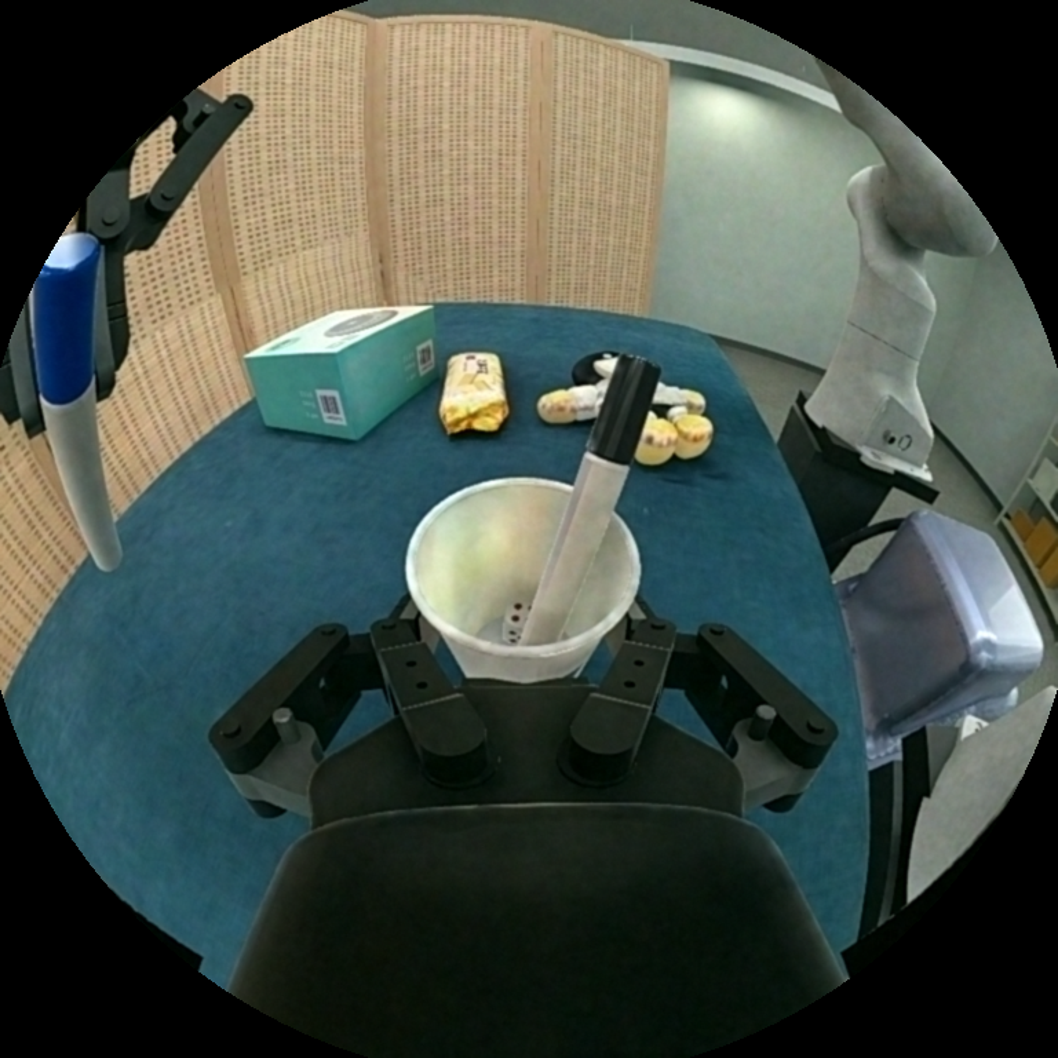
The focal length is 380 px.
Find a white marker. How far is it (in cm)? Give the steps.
Pixel: (564, 559)
Edges: (552, 548), (592, 562)
Size in the image = √((592 - 552)² + (562 - 548)²) = 42 px
Actual size ≈ 1.5 cm
Depth = focal length × actual size / size in the image = 380 × 1.5 / 42 = 13.6 cm
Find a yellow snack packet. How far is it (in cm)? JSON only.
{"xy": [470, 386], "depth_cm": 35.4}
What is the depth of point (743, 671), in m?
0.083
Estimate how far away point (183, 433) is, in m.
0.555
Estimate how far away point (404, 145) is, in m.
0.646
